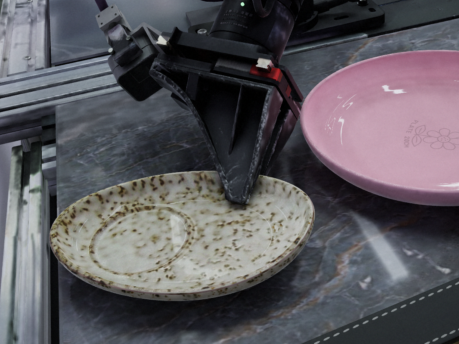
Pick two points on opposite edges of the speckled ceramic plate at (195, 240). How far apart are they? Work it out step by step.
Actual size ≈ 16.9 cm
Edges: (49, 235), (309, 235)
Size in the image = 309 - 49 = 260 px
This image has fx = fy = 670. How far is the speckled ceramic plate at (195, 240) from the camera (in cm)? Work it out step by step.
Distance from the camera = focal length × actual size / size in the image = 670 × 16.9 / 260 = 43.5 cm
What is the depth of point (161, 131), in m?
0.576
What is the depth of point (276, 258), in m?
0.382
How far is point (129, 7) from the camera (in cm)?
82.1
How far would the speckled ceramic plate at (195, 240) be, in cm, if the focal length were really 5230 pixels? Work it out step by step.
Distance from the camera = focal length × actual size / size in the image = 5230 × 16.9 / 260 = 339.9 cm
